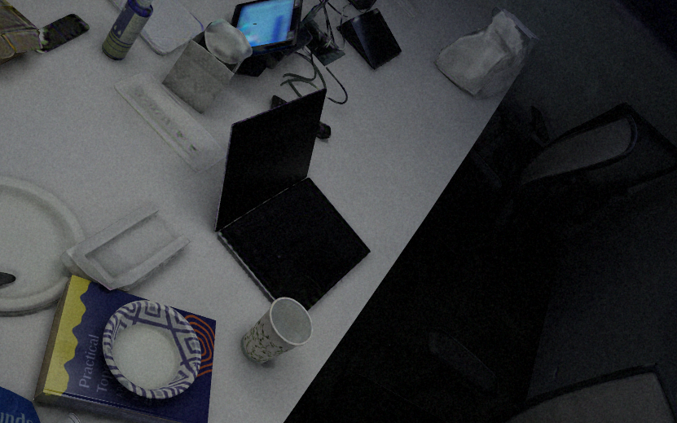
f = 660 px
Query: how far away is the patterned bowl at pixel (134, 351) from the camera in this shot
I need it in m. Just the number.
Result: 0.96
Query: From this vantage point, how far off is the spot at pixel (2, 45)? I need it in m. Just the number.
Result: 1.10
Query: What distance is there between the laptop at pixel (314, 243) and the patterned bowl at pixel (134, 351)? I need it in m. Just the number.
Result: 0.54
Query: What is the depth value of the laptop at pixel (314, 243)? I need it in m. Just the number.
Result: 1.42
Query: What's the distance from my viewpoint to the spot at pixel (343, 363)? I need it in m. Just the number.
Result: 2.35
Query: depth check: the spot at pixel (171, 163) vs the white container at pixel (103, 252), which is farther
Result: spot at pixel (171, 163)
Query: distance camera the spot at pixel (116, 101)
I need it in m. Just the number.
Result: 1.30
